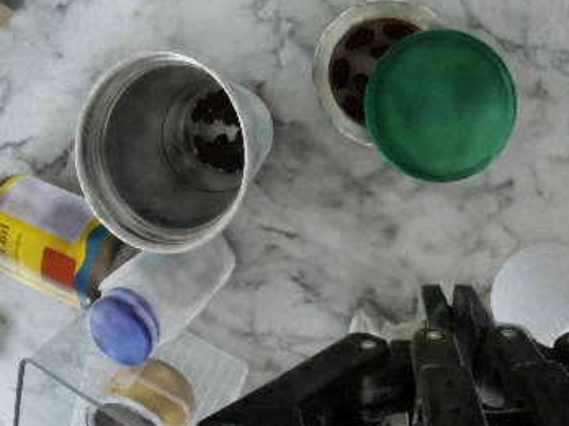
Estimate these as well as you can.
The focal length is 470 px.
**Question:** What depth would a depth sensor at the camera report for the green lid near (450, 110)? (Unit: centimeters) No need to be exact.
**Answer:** 24 centimetres

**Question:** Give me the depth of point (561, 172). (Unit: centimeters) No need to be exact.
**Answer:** 29 centimetres

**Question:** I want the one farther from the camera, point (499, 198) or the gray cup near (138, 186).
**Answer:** point (499, 198)

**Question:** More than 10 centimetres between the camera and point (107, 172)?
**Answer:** yes

